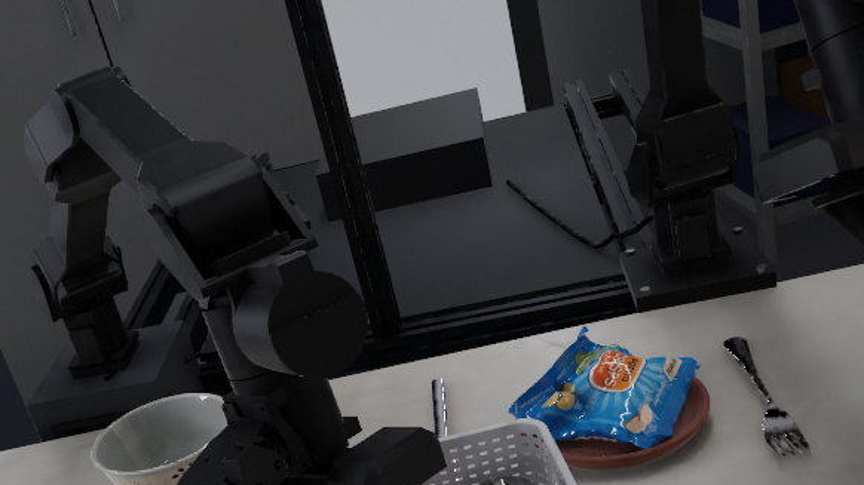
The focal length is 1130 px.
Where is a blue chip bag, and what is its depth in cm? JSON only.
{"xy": [607, 396], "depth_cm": 86.4}
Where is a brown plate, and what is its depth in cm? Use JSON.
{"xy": [603, 459], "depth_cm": 82.9}
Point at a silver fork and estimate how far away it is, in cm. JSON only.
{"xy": [775, 418], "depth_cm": 84.3}
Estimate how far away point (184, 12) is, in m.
2.290
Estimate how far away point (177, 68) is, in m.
2.337
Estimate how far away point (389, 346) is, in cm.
122.2
